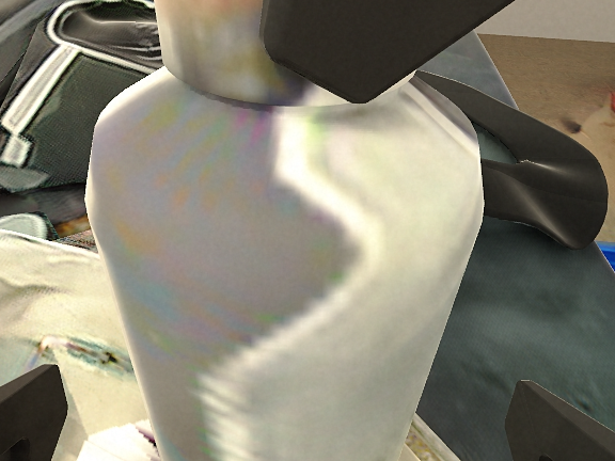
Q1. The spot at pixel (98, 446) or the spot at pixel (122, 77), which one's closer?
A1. That would be the spot at pixel (98, 446).

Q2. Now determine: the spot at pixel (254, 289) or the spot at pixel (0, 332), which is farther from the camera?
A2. The spot at pixel (0, 332) is the farther one.

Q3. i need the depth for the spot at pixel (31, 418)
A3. Roughly 92 millimetres.

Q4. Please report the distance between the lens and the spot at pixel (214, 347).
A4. It's roughly 64 millimetres from the lens.

